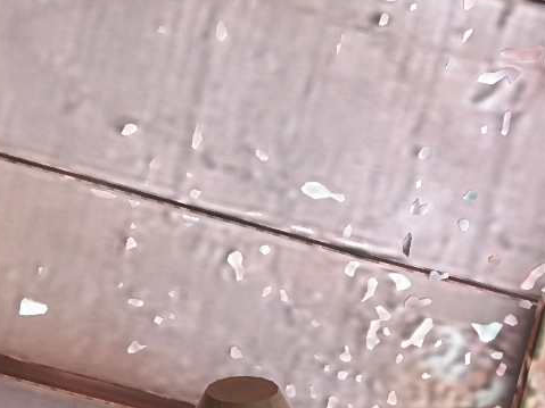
Report the depth value at pixel x=366, y=15. [cm] Answer in a sentence.
=> The estimated depth of pixel x=366, y=15 from the camera is 28 centimetres.
Are the camera and pixel x=426, y=171 separated by more than 10 centimetres?
=> Yep.
What distance is pixel x=373, y=113 from the camera at (cm)? Answer in a sentence.
=> The estimated depth of pixel x=373, y=113 from the camera is 28 centimetres.
For the log: distance between pixel x=373, y=113 and pixel x=126, y=218 (cm)? Answer in a sentence.
=> The distance from pixel x=373, y=113 to pixel x=126, y=218 is 8 centimetres.
Compute the depth of pixel x=126, y=218 in camera coordinates. [cm] Answer in a sentence.
=> Along the camera's viewing axis, pixel x=126, y=218 is 29 centimetres out.
How far does pixel x=431, y=233 lie from the point of view of this shot (cm)? Answer in a sentence.
=> The distance between the lens and pixel x=431, y=233 is 29 centimetres.
